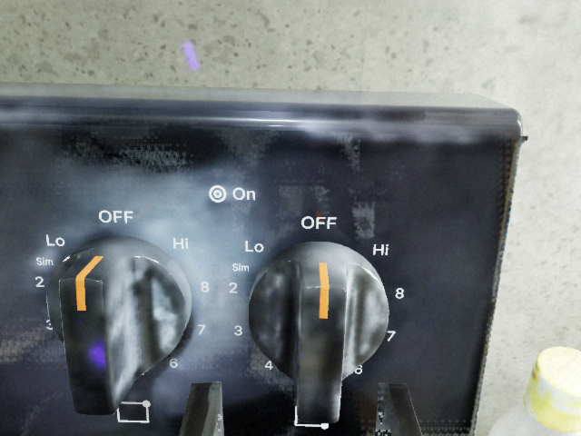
Question: What's the spacing between the jaw tips and point (334,117)?
(a) 5.3 cm
(b) 9.3 cm
Answer: (b)

Question: In the camera's picture, would you move the gripper up or down to point at point (323,160)?
(a) down
(b) up
Answer: (b)

Question: Please estimate the fingertips' distance from point (532,59).
(a) 22.3 cm
(b) 11.3 cm
Answer: (a)

Question: Along the approach direction, how far must the gripper still advance to reach point (323,160)?
(a) 10.4 cm
(b) 6.3 cm
Answer: (b)

